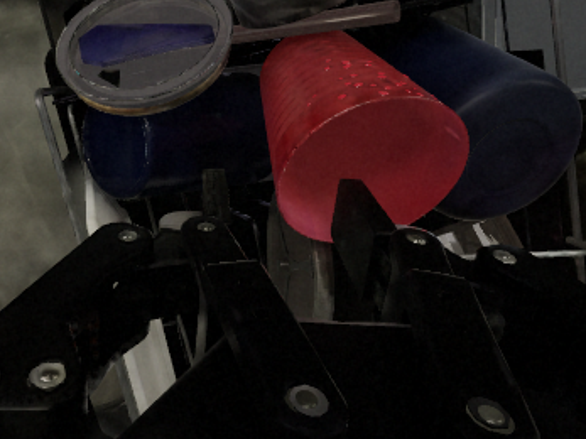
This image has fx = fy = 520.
Input: What is the depth value of pixel (x=161, y=37)? Tell me briefly.
Output: The depth is 23.7 centimetres.
Input: How do the black dish rack at (x=541, y=220) and the round lid at (x=141, y=70) compare, which is closer to the camera? Tell me briefly.
Output: That's the round lid.
Input: Of pixel (x=31, y=262) and pixel (x=203, y=360), which has the smaller depth? Tell me briefly.
Output: Pixel (x=203, y=360) is in front.
Input: which is nearer, pixel (x=345, y=171) or pixel (x=4, y=140)
Tell me briefly.
Output: Pixel (x=345, y=171) is closest.
Input: What is the depth value of pixel (x=559, y=294)? Tell me briefly.
Output: Looks like 12.3 centimetres.
Input: How far does the camera sit from pixel (x=14, y=70)? Tell me briefly.
Output: About 48.5 centimetres.
